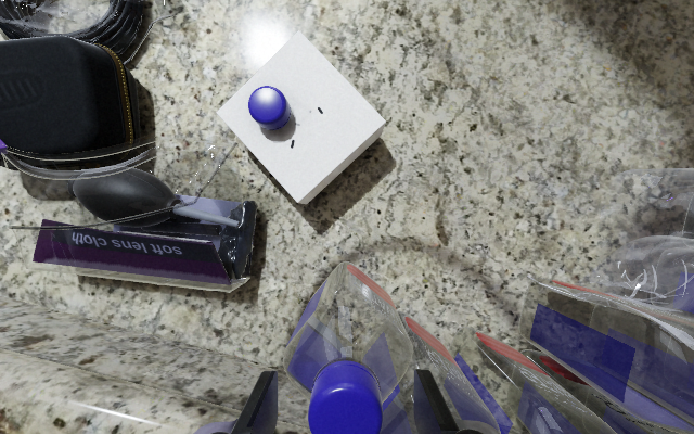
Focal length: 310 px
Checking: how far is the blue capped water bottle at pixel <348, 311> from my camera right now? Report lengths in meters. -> 0.165 meters
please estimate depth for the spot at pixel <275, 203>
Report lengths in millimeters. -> 304 millimeters
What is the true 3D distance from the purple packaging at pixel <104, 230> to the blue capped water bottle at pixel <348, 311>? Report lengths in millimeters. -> 198 millimeters
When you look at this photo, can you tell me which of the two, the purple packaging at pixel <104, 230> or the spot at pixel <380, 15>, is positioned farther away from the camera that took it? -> The spot at pixel <380, 15>
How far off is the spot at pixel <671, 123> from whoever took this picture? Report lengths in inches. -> 11.7 inches
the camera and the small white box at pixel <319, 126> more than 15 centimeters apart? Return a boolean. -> True
